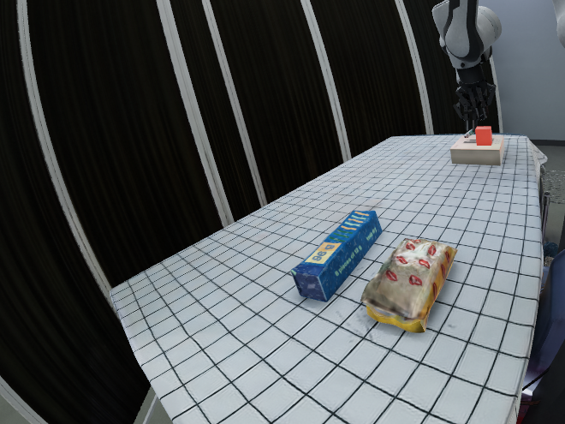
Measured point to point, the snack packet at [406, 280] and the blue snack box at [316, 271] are 12 cm apart.
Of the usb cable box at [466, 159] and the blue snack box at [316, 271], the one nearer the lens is the blue snack box.
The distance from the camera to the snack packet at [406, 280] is 31 cm.
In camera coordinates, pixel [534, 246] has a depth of 31 cm.
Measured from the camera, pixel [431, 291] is 28 cm away.
